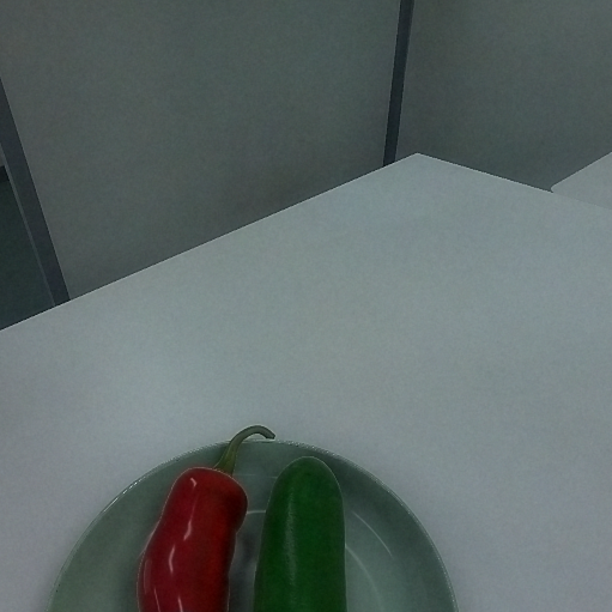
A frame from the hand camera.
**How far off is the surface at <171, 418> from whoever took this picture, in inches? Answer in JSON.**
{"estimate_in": 14.4}

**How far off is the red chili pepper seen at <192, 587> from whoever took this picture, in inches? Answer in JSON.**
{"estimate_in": 8.7}

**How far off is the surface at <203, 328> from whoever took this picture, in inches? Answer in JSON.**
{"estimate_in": 17.9}

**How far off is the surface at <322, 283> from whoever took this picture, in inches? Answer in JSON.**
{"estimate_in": 20.1}

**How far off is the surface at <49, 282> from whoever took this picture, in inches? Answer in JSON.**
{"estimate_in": 38.8}

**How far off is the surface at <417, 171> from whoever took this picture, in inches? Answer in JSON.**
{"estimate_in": 29.1}

